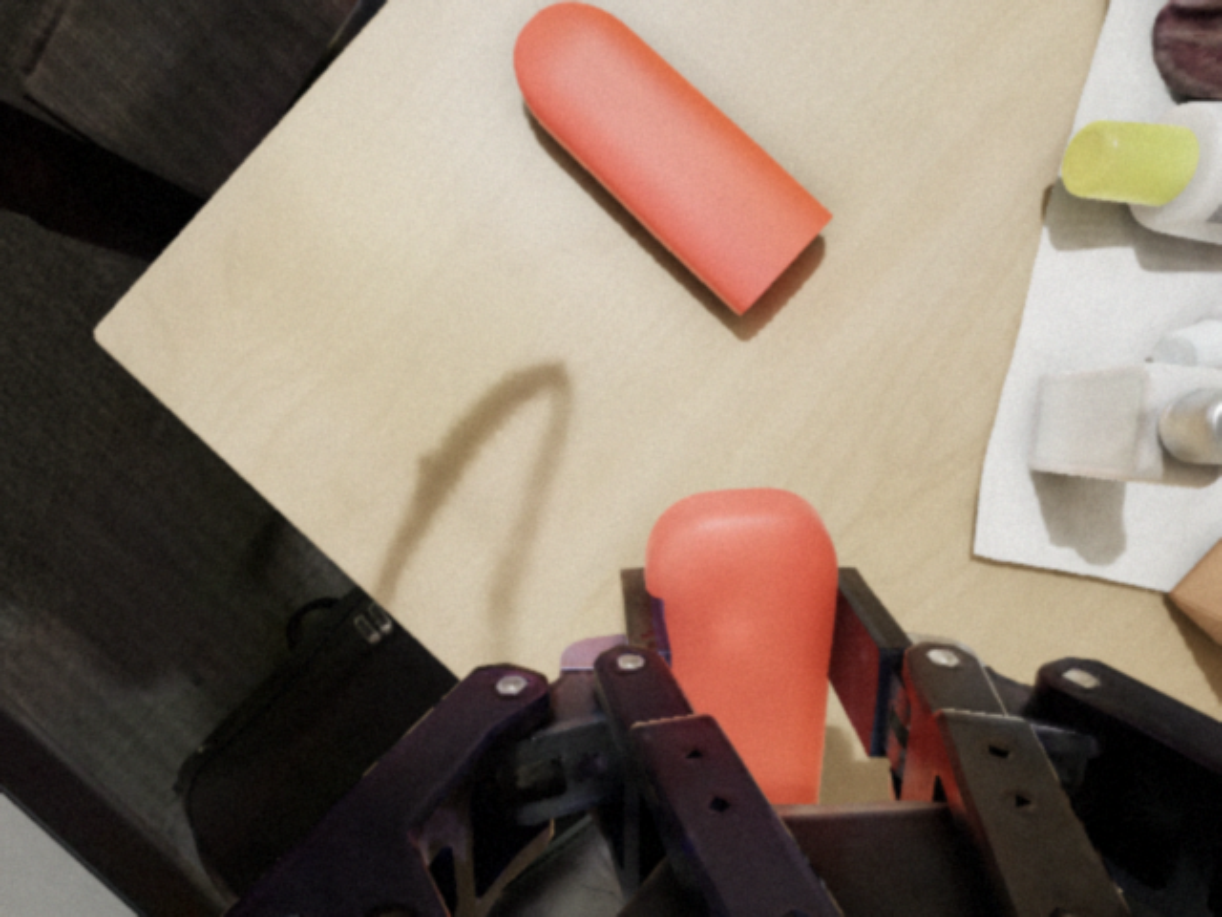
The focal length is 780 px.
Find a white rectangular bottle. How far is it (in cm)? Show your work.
Position in the image: (1102, 423)
Edges: (1122, 480), (1135, 363)
Size in pixels = √((1135 - 1122)² + (480 - 363)²) = 118 px
Physical size ≈ 3.1 cm
Distance from the camera = focal length × physical size / size in pixels = 780 × 3.1 / 118 = 20.5 cm
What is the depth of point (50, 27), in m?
1.005
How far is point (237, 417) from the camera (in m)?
0.257
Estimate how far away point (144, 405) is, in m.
1.031
